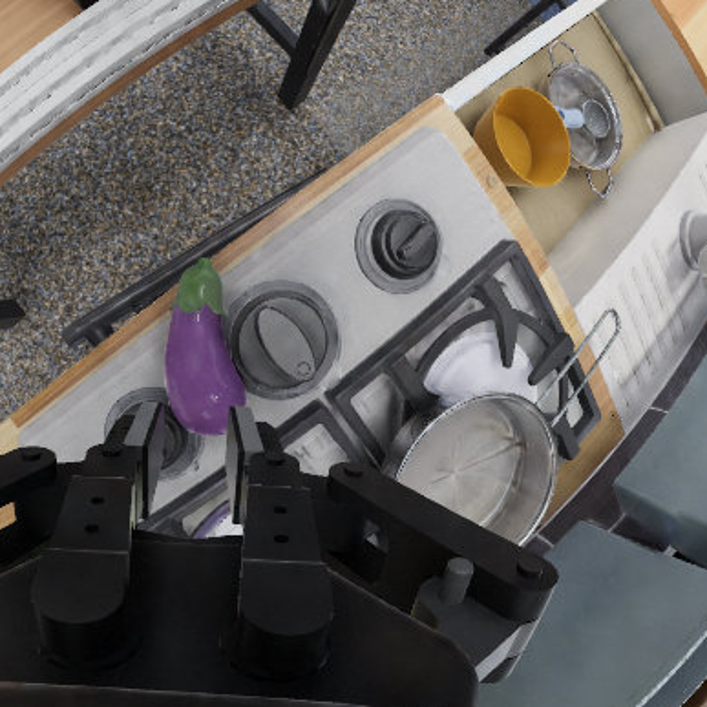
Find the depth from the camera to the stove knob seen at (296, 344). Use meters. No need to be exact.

0.22 m

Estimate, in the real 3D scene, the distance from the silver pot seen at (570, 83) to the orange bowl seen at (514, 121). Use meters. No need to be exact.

0.10 m

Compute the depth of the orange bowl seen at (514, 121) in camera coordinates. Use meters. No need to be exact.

0.38 m

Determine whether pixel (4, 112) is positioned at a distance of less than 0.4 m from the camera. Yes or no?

yes

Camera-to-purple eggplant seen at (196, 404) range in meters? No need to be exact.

0.19 m

